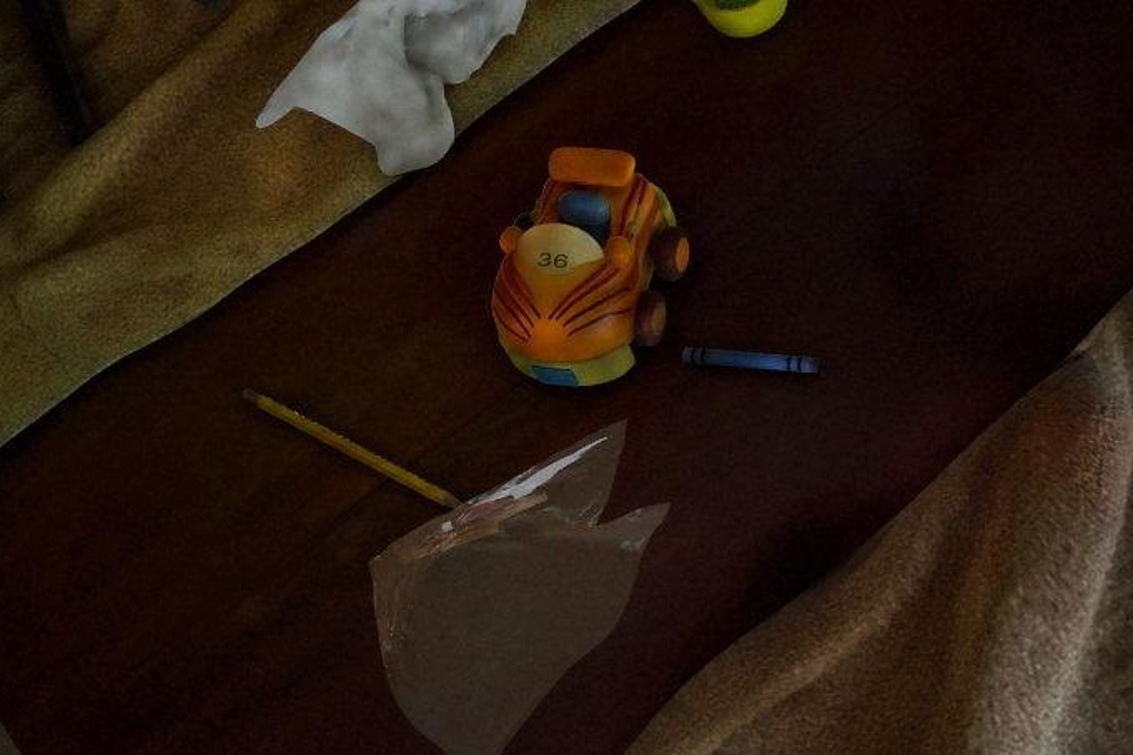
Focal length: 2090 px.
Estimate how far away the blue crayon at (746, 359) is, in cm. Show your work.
Physical size ≈ 7.3 cm
Edge pixels: (682, 354), (818, 365)
Size in pixels = √((818 - 682)² + (365 - 354)²) = 136 px
Depth = focal length × physical size / size in pixels = 2090 × 7.3 / 136 = 112.2 cm
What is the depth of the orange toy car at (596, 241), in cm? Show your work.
Physical size ≈ 13.0 cm
Edge pixels: (547, 383), (628, 153)
Size in pixels = √((628 - 547)² + (383 - 153)²) = 244 px
Depth = focal length × physical size / size in pixels = 2090 × 13.0 / 244 = 111.4 cm
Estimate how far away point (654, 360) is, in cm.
111.7
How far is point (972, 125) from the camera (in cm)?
112.8
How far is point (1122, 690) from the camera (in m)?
0.937
